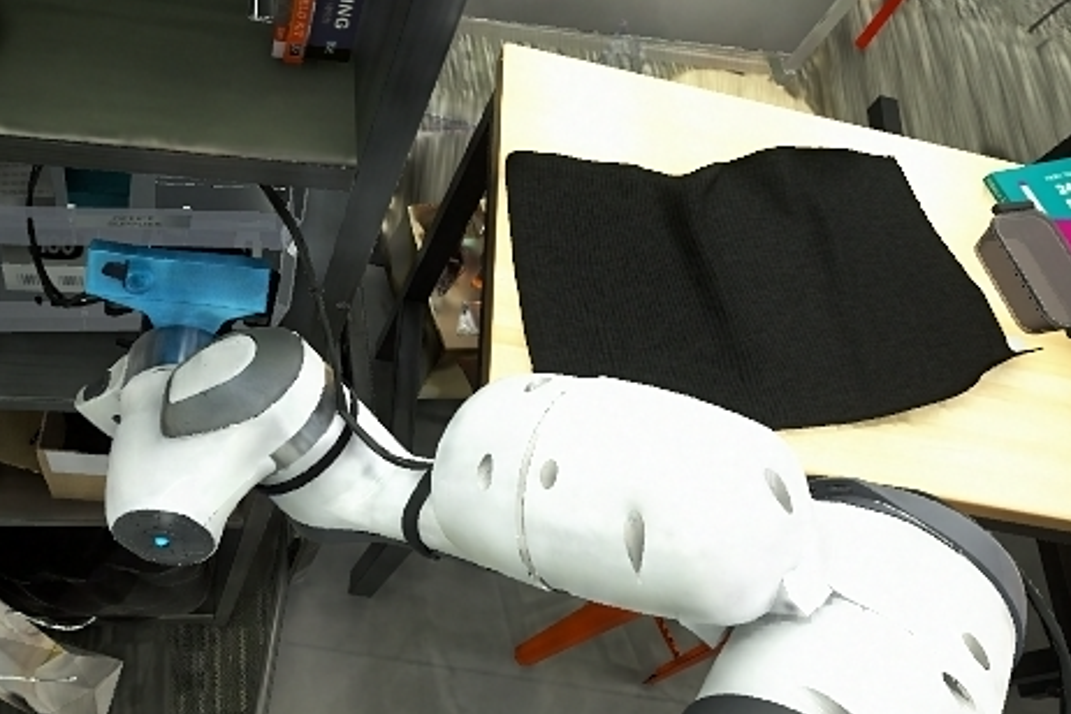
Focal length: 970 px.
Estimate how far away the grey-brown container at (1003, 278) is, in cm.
131.6
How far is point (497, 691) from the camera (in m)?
1.895
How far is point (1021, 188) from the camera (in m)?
1.468
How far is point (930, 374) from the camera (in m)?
1.272
